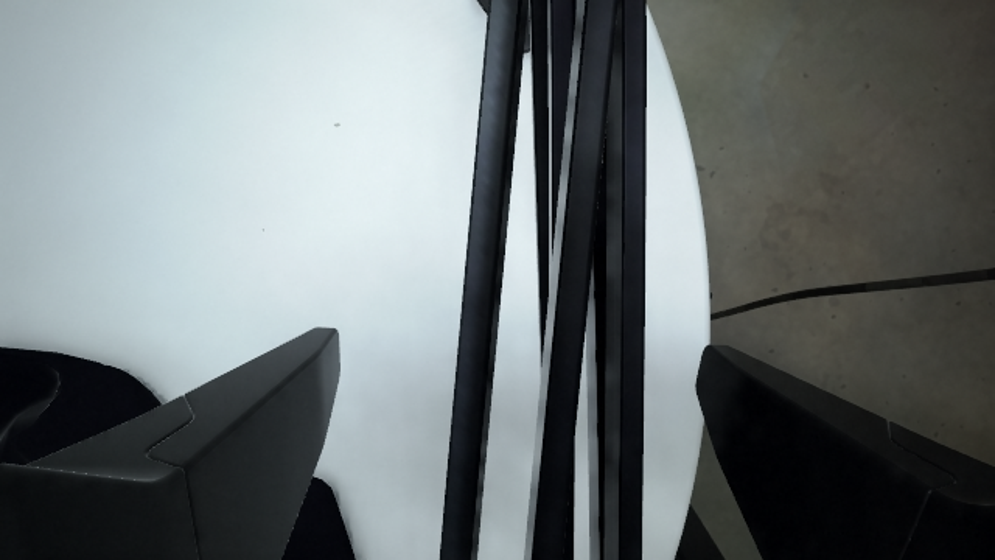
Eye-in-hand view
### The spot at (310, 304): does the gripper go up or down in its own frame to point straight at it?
To aim directly at the spot at (310, 304), the end effector must shift, in its own frame, down.

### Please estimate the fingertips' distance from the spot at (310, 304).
About 24.2 centimeters from the spot at (310, 304).

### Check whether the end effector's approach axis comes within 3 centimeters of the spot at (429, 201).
No

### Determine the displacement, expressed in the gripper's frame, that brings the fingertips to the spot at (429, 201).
The gripper should go 3.3 centimeters left, 2.7 centimeters down and 21.8 centimeters forward.

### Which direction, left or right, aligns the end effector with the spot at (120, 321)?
My answer: left.

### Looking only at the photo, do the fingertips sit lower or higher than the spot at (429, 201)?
The fingertips are lower in the photo.

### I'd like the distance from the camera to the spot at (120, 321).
About 33.7 centimeters from the camera.

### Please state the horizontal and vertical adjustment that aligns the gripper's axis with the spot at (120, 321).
In the gripper frame, pointing the fingers straight at the spot at (120, 321) calls for a shift of 20.9 centimeters left and 9.3 centimeters down.

